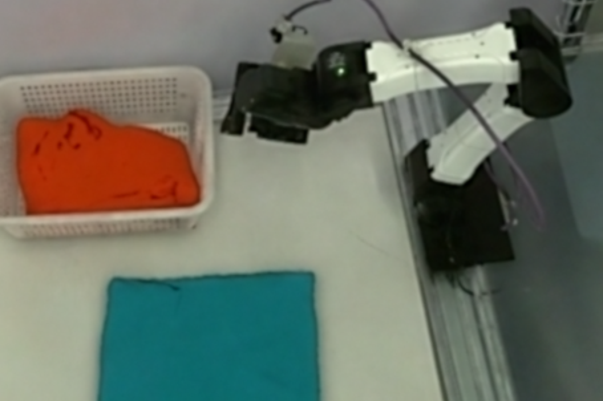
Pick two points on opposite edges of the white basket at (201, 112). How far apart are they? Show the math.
True span ≈ 25.5 cm
Edges: (90, 70), (99, 234)
Apparent span = √((99 - 90)² + (234 - 70)²) = 164 px
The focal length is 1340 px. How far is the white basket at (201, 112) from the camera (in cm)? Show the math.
Distance from the camera = focal length × true span / apparent span = 1340 × 25.5 / 164 = 208.4 cm
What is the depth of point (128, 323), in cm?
193.5
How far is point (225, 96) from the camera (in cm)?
217.4
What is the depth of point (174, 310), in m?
1.951
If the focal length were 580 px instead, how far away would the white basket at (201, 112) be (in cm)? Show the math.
Distance from the camera = focal length × true span / apparent span = 580 × 25.5 / 164 = 90.2 cm
